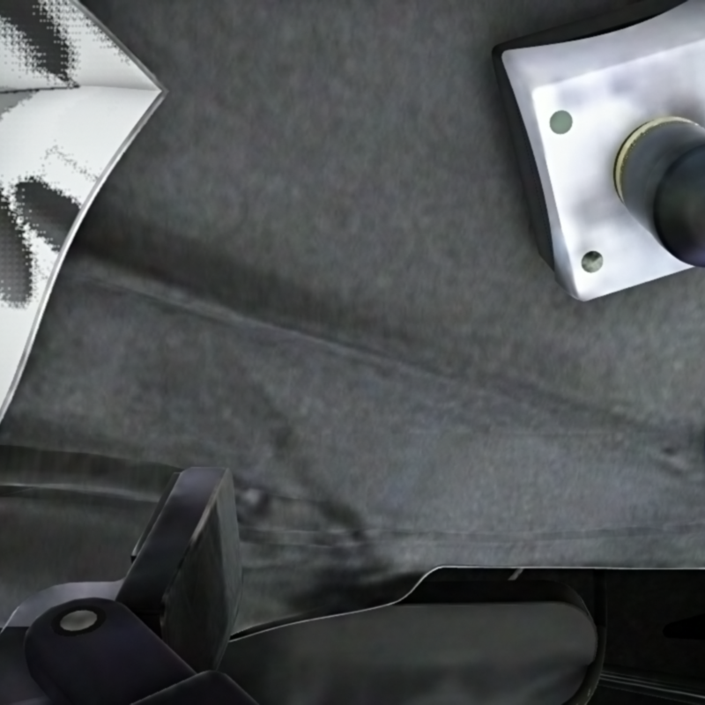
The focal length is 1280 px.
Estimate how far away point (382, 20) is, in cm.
42.4
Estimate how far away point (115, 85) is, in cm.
37.4
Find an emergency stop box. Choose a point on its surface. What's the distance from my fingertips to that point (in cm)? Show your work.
Where the fingertips would meet: at (526, 483), depth ≈ 19.9 cm
Emergency stop box: at (679, 111), depth ≈ 39.9 cm
Ahead = object depth - fingertip depth = 39.9 - 19.9 = 20.0 cm
Right of the fingertips ≈ 5.0 cm
Down from the fingertips ≈ -9.5 cm
Distance = sqrt(ahead^2 + right^2 + down^2) = sqrt(20.0^2 + 5.0^2 + (-9.5)^2) = 22.7 cm
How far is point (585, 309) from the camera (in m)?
0.483
